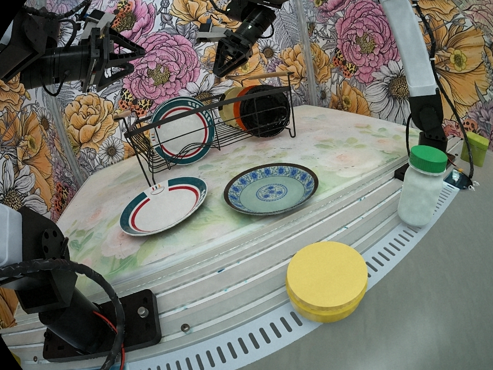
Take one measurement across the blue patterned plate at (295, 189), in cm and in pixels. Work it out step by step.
True span ≈ 15.1 cm
Opposite edges: (223, 198), (318, 179)
Apparent span = sqrt((318 - 223)^2 + (198 - 179)^2) = 97 px
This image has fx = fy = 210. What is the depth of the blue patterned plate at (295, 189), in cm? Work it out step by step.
Depth = focal length * true span / apparent span = 210 * 15.1 / 97 = 32.7 cm
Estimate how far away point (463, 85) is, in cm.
37.4
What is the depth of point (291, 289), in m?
0.158
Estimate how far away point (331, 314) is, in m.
0.141
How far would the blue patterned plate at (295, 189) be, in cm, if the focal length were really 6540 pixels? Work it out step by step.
Depth = focal length * true span / apparent span = 6540 * 15.1 / 97 = 1018.1 cm
